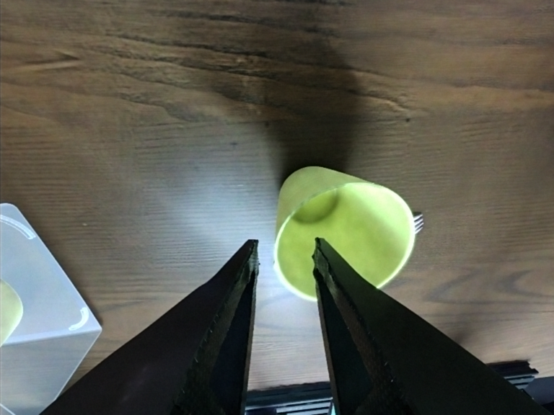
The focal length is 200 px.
- Work out which of the surface at <34, 188> and the surface at <362, 264> is closer to the camera. Reply in plain English.
- From the camera's viewpoint, the closer of the surface at <34, 188> and the surface at <362, 264> is the surface at <362, 264>.
- Work out which of the surface at <214, 8> and the surface at <104, 261> is closer to the camera. Reply in plain English.
- From the camera's viewpoint, the closer of the surface at <214, 8> and the surface at <104, 261> is the surface at <214, 8>.
- Work out which of the surface at <519, 341> and the surface at <490, 163> is closer to the camera. Reply in plain English.
- From the camera's viewpoint, the closer of the surface at <519, 341> and the surface at <490, 163> is the surface at <490, 163>.
- Say whether the surface at <392, 197> is located less than 40 millimetres from the camera that shot this.
- No.
- What's the as-the-crow-flies distance from the surface at <362, 264> to the surface at <104, 261>? Reply in plain English.
- The 3D distance between the surface at <362, 264> and the surface at <104, 261> comes to 236 millimetres.
